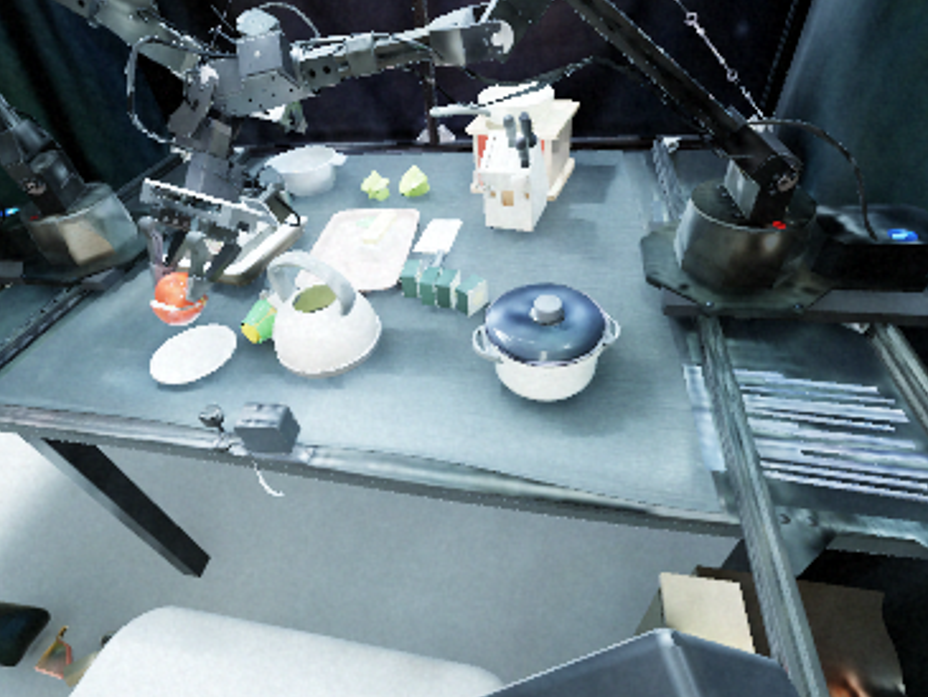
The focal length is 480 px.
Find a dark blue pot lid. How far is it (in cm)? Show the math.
Location: (514, 329)
Opposite edges: (483, 325), (607, 325)
Span in the image = 607 - 483 = 124 px
True span: about 12.1 cm
Depth = focal length * true span / span in the image = 480 * 12.1 / 124 = 46.8 cm
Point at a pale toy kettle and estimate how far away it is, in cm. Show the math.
Location: (324, 337)
Opposite edges: (303, 252), (338, 373)
Span in the image = sqrt((338 - 303)^2 + (373 - 252)^2) = 126 px
True span: about 13.6 cm
Depth = focal length * true span / span in the image = 480 * 13.6 / 126 = 51.8 cm
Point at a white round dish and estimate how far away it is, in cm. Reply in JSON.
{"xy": [212, 344], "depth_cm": 59.9}
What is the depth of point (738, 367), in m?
0.500
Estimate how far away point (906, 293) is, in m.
0.511
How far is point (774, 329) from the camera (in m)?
0.536
